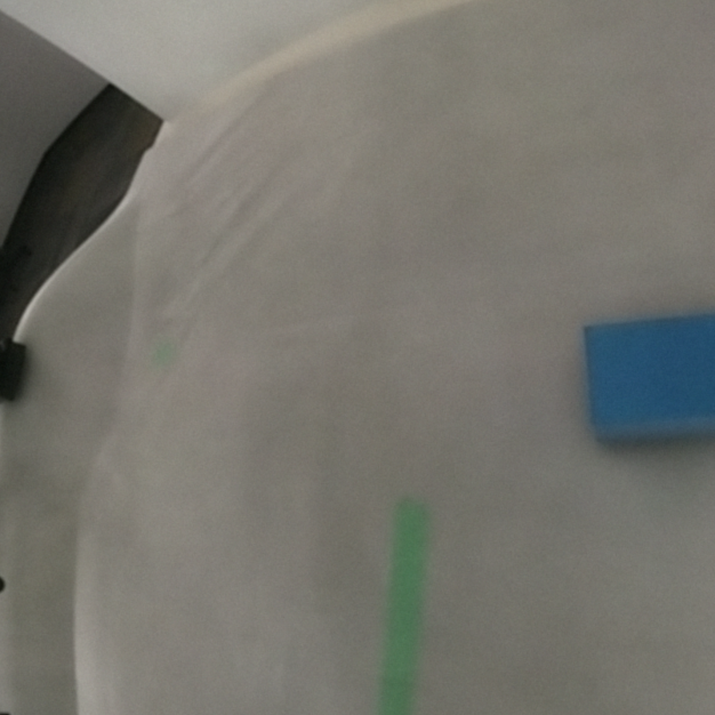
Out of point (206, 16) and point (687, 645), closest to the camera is point (687, 645).
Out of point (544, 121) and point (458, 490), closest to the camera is point (458, 490).
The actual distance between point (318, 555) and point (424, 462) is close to 8.2 cm.
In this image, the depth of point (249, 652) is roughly 25.0 cm.
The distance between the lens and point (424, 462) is 23.3 cm.
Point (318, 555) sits 24.8 cm from the camera.
